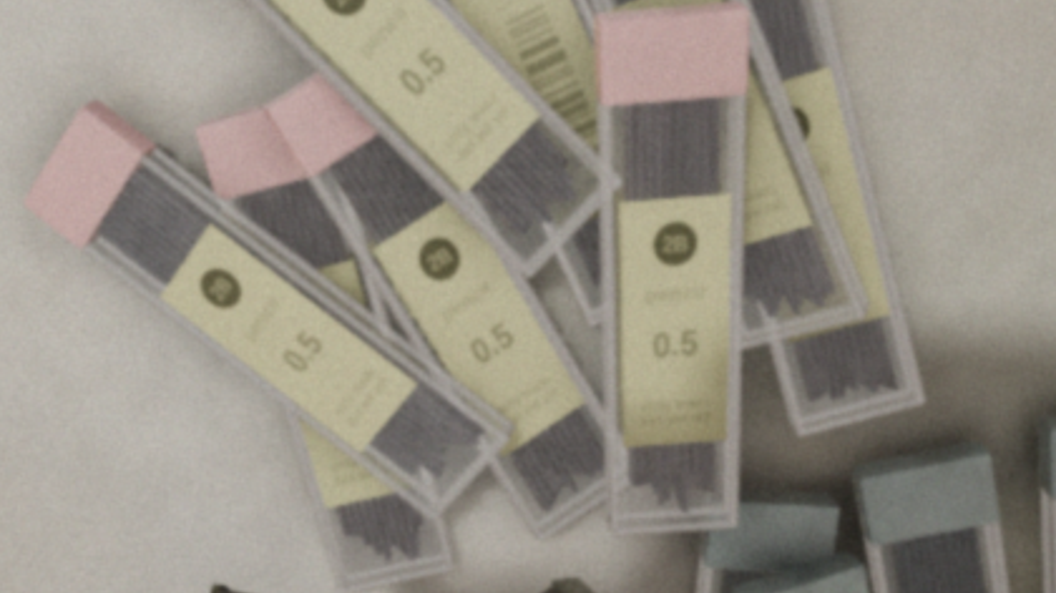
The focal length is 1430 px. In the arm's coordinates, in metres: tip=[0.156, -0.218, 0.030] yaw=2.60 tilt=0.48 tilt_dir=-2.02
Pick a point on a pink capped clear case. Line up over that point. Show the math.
Pink capped clear case: at (408, 435)
Where the gripper would land: (403, 393)
Gap right in the image ~ 0.001 m
Gap up in the image ~ -0.007 m
Image right, in the arm's axes = (cos(yaw), sin(yaw)) = (cos(2.60), sin(2.60)) = (-0.857, 0.516)
Image up, in the arm's axes = (-sin(yaw), cos(yaw)) = (-0.516, -0.857)
Move = gap right * image right + gap up * image up = 0.001 * (-0.857, 0.516) + (-0.007) * (-0.516, -0.857) = (0.003, 0.007) m
Target = tip + move = (0.156, -0.218) + (0.003, 0.007) = (0.159, -0.211) m
Length of the move = sqrt(0.003**2 + 0.007**2) = 0.008 m
Already lined up (within 0.02 m)? 0.008 < 0.02, so yes
